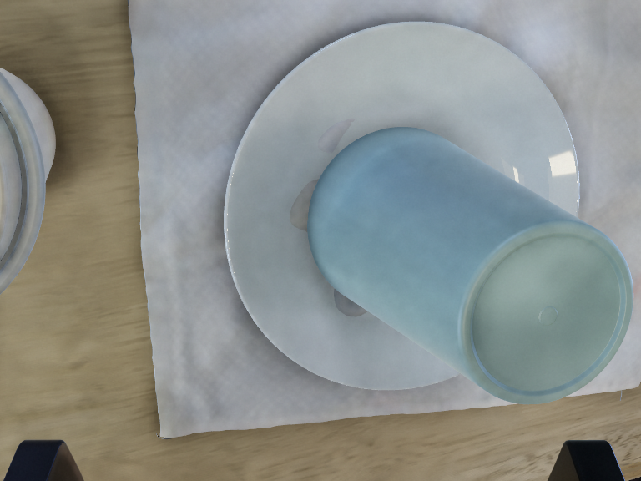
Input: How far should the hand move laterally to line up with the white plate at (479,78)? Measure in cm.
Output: 7.3 centimetres to the right
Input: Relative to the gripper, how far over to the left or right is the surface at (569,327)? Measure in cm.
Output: 7.3 centimetres to the right
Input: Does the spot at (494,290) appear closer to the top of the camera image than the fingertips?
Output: yes
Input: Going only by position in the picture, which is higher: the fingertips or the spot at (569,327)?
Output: the spot at (569,327)
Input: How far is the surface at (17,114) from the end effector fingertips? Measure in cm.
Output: 10.4 centimetres
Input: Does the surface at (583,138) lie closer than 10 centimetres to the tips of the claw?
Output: no
